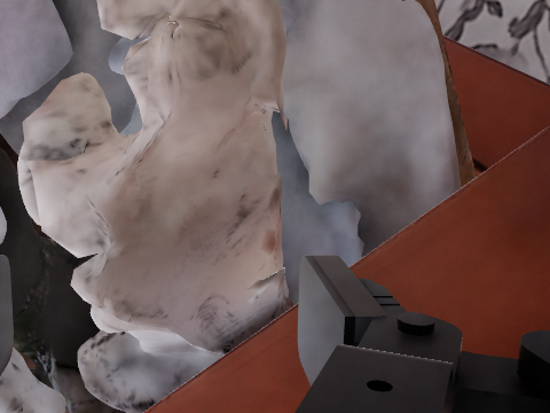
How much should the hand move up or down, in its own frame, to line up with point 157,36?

Up by 5.3 cm

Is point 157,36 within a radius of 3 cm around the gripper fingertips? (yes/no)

No

